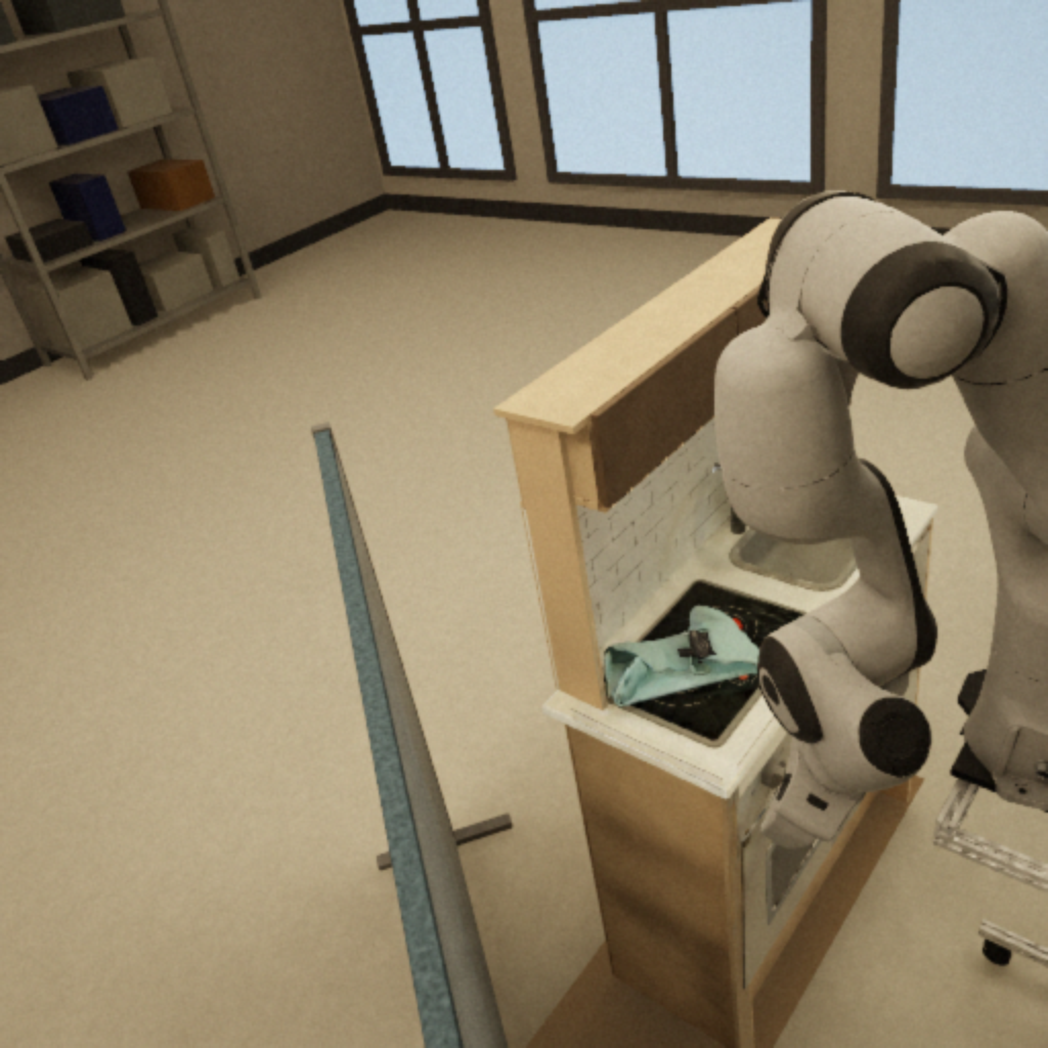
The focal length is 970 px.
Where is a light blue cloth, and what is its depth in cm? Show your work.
Location: (653, 668)
Endpoints: (606, 669), (746, 635)
Apparent span = √((746 − 606)² + (669 − 635)²) = 144 px
Actual span ≈ 19.3 cm
Distance = focal length × actual span / apparent span = 970 × 19.3 / 144 = 130.0 cm
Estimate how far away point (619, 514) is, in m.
1.309
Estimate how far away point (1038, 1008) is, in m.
1.521
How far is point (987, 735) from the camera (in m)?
1.046
